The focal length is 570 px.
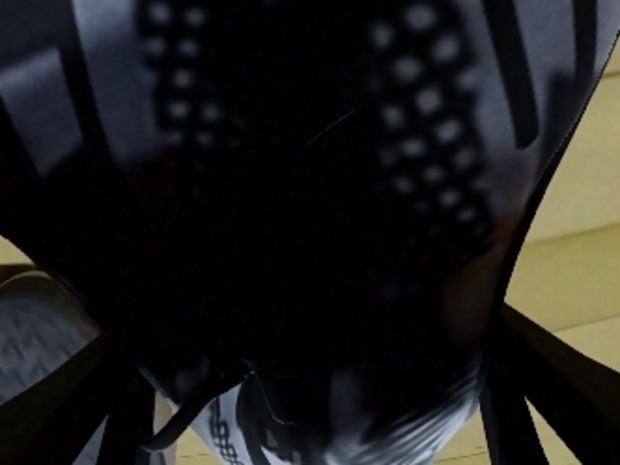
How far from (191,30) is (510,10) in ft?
0.111

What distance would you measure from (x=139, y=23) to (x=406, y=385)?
70mm

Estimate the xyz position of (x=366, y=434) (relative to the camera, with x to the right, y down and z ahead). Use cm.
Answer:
(1.1, 3.7, 10.0)

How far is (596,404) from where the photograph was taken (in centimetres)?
6.5

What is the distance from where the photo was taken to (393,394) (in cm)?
9.4

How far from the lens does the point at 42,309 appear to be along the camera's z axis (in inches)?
7.50

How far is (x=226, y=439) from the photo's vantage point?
111 millimetres

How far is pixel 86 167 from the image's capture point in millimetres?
67

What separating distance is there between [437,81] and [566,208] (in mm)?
142

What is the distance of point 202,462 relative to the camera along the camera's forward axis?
0.333m

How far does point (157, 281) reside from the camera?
0.085 meters

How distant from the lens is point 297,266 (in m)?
0.080

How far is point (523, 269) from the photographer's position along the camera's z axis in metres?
0.197

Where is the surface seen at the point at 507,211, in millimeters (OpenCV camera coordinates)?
(25, -3, 69)

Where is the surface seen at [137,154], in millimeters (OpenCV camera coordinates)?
(-22, -10, 70)
